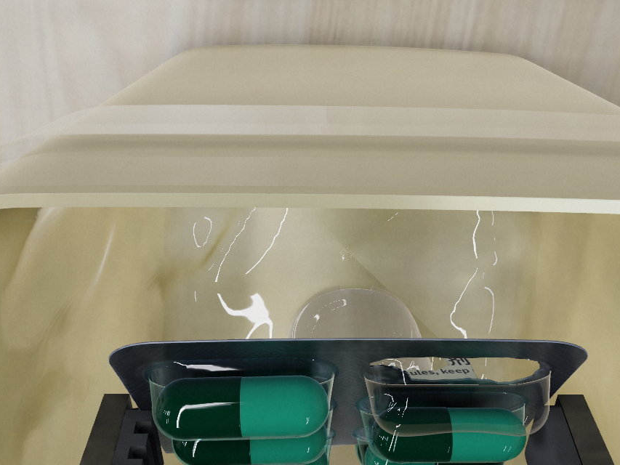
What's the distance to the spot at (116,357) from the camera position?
0.083 m
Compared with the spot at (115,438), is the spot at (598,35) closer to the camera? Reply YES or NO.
NO
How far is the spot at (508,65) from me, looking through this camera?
0.209 m
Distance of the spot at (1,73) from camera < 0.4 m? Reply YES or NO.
YES
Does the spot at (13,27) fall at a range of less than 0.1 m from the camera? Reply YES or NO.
NO
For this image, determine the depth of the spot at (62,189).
0.097 m
